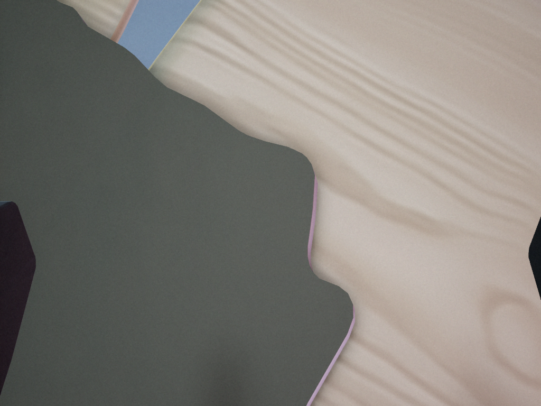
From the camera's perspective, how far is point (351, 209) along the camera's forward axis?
232 mm

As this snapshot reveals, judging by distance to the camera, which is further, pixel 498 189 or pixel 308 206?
pixel 498 189

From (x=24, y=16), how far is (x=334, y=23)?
0.136m

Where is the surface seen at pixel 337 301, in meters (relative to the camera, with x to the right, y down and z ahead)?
(0.027, 0.039, 0.211)

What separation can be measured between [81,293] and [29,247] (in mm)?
119

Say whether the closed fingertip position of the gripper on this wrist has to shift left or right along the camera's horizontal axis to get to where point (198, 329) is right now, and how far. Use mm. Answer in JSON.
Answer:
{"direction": "left", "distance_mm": 29}

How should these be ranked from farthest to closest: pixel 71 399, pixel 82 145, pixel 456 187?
pixel 456 187, pixel 82 145, pixel 71 399

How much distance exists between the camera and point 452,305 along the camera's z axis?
22.7 cm

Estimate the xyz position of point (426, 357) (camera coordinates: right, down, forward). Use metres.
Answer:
(0.065, 0.064, 0.221)

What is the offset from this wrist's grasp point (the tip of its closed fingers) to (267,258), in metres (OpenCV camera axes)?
(-0.003, 0.018, 0.122)

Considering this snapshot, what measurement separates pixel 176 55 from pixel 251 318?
0.121 meters

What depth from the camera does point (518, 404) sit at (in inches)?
8.70

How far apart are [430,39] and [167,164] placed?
5.45 inches

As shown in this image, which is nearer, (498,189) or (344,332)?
(344,332)

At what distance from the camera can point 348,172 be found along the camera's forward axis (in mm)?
235

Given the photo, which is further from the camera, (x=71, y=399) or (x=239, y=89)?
(x=239, y=89)

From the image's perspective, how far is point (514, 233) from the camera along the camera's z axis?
23.6cm

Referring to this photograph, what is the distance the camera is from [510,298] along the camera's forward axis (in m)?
0.230

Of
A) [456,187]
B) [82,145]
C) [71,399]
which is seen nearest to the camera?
[71,399]

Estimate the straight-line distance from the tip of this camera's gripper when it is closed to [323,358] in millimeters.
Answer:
130

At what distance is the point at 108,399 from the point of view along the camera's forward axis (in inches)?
7.71

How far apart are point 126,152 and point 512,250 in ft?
0.563

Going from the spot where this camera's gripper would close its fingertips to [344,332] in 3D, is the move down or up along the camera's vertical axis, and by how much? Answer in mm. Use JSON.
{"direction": "down", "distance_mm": 47}

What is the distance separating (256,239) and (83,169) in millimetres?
75

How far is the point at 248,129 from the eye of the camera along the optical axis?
0.235 meters

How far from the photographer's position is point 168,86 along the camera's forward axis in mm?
236

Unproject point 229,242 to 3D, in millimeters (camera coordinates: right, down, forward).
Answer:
(-17, 16, 212)
